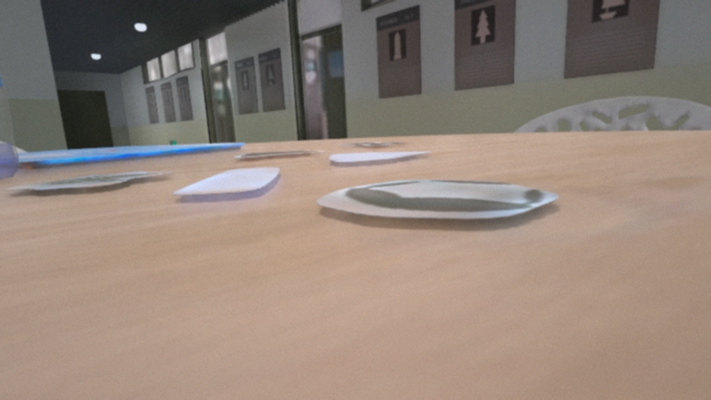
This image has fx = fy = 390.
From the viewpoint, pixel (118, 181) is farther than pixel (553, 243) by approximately 95 mm.
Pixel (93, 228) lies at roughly 88 mm from the camera.
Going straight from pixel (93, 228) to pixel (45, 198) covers 70 mm.
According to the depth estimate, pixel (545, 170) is 146 mm from the camera.
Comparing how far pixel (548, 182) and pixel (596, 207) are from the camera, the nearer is pixel (596, 207).
